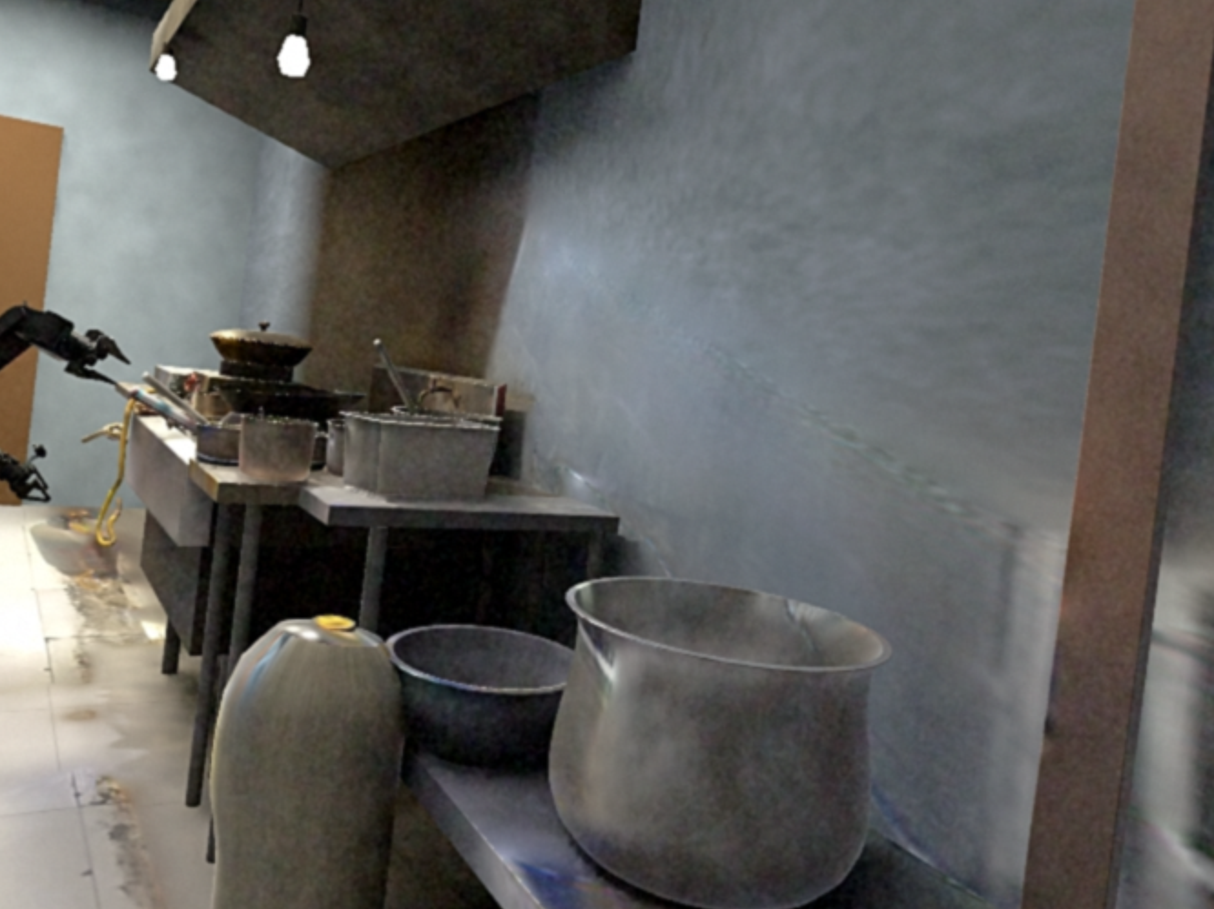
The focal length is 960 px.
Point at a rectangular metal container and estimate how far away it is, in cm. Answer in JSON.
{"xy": [396, 450], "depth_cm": 192.0}
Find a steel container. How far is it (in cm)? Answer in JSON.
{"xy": [279, 452], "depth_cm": 194.3}
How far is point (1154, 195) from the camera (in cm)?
113.3
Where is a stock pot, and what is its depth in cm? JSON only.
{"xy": [697, 758], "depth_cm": 111.9}
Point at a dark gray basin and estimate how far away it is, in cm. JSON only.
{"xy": [474, 718], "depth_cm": 140.6}
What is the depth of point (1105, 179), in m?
1.264
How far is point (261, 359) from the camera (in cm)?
331.7
